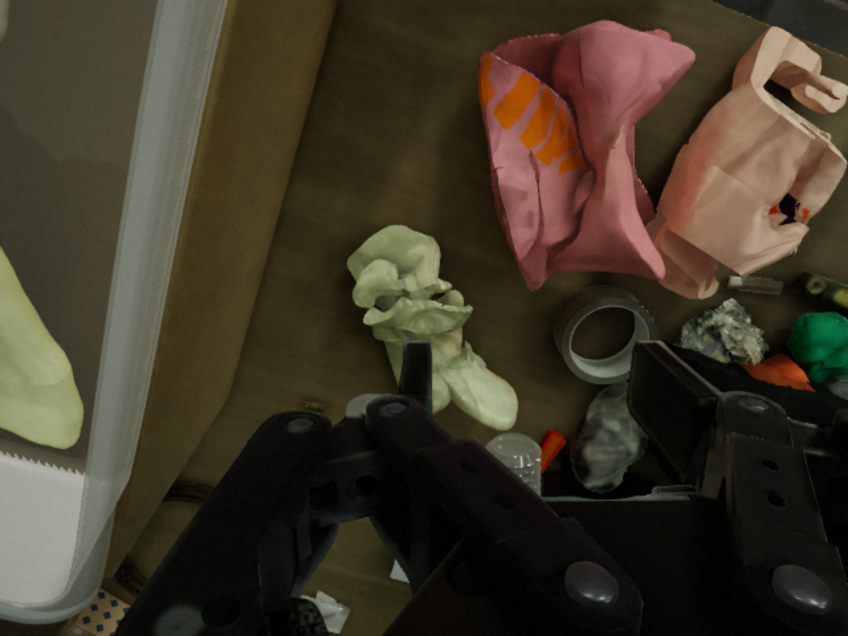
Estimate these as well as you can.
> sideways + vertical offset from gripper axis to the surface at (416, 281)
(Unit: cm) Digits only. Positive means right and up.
[-2.8, -8.9]
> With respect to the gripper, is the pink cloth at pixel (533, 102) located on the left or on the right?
right
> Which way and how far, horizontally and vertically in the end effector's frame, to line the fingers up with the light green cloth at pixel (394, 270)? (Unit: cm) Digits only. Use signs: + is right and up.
[-4.8, -8.2]
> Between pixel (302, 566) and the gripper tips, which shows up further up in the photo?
the gripper tips
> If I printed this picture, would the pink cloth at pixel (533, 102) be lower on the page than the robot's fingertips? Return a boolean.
false
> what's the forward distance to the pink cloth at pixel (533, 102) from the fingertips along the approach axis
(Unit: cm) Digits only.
35.0
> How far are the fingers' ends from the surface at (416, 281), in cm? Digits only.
37.9
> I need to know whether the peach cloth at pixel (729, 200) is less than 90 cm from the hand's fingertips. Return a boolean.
true
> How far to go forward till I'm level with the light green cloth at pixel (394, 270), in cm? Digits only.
37.6
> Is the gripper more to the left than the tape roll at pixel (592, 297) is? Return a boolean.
true
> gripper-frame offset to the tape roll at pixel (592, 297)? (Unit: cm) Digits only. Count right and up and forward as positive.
[14.5, -11.5, 39.3]
